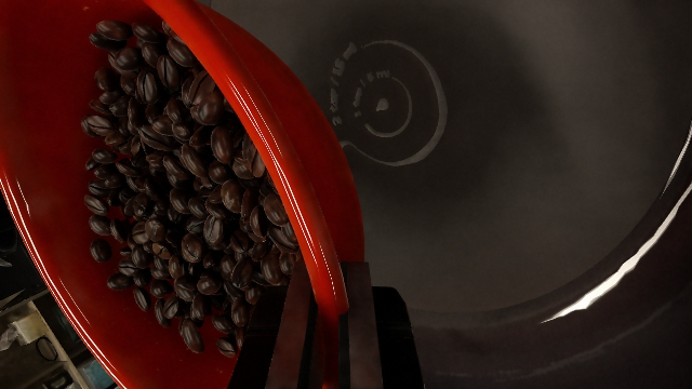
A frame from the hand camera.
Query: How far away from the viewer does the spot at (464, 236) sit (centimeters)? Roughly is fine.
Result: About 19 centimeters.
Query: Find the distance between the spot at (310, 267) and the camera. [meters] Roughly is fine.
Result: It's about 0.07 meters away.
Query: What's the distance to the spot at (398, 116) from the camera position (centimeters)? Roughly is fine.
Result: 18 centimeters.
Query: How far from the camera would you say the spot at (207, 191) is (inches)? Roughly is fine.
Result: Somewhere near 6 inches.
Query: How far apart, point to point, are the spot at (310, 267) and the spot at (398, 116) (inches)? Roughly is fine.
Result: Just about 5 inches.
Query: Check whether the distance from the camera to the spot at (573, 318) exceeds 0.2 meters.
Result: no
